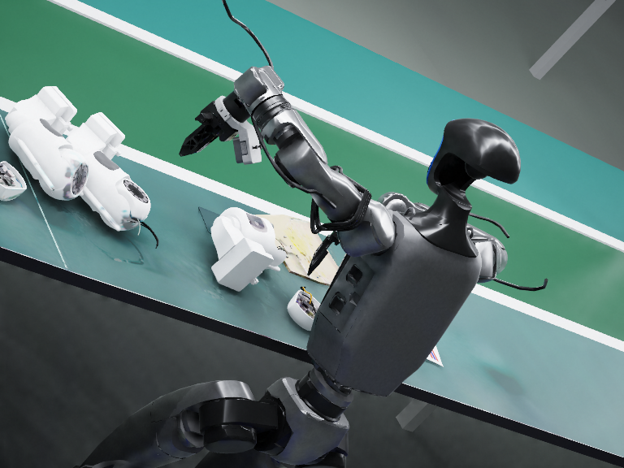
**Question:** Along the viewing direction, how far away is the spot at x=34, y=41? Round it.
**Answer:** The camera is 445 centimetres from the spot at x=34, y=41.

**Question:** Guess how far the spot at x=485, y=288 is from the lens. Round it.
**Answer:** Depth: 511 centimetres.

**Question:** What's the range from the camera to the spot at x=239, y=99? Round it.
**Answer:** Estimated at 400 centimetres.

